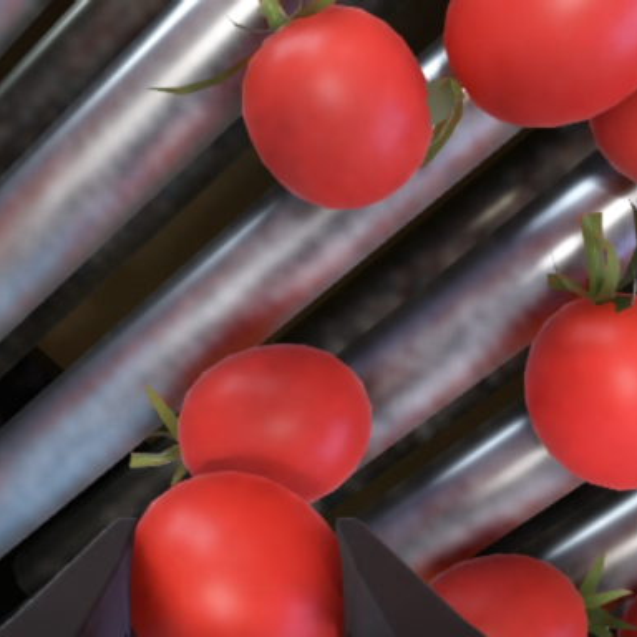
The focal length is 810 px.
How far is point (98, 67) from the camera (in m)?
0.179
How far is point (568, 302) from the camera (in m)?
0.133
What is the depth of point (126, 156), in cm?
12.2
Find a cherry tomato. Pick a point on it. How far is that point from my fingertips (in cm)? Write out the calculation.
Where the fingertips would meet: pixel (237, 555), depth ≈ 10.9 cm
Cherry tomato: pixel (339, 75), depth ≈ 10.0 cm
Ahead = object depth - fingertip depth = 10.0 - 10.9 = -0.9 cm
Right of the fingertips ≈ 1.3 cm
Down from the fingertips ≈ -6.2 cm
Total distance = sqrt(ahead^2 + right^2 + down^2) = sqrt((-0.9)^2 + 1.3^2 + (-6.2)^2) = 6.4 cm
